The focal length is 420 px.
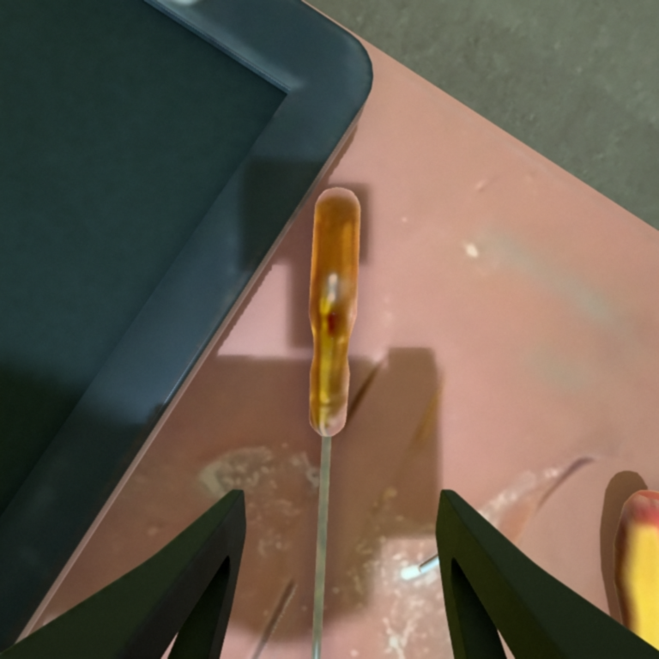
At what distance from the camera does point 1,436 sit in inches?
4.68

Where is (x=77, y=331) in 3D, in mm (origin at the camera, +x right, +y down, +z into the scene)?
(-74, 1, 123)

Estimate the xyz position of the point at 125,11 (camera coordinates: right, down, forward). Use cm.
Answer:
(-6.5, -10.1, 13.3)

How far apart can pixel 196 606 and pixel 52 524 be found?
0.179ft

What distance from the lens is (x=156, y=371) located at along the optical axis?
120 mm

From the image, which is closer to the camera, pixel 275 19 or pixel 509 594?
pixel 509 594

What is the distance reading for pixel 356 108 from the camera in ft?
0.440

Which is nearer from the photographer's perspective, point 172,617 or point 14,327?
point 172,617

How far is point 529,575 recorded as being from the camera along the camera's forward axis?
0.212 ft

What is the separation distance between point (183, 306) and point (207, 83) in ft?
0.240

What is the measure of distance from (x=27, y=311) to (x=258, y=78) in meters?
0.101

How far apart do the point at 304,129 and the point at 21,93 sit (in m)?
0.086

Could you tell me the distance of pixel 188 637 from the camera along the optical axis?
0.084 metres

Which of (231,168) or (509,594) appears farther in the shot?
(231,168)

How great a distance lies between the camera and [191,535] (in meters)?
0.079

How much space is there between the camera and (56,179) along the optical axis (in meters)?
0.126

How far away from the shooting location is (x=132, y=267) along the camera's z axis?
12.7 centimetres
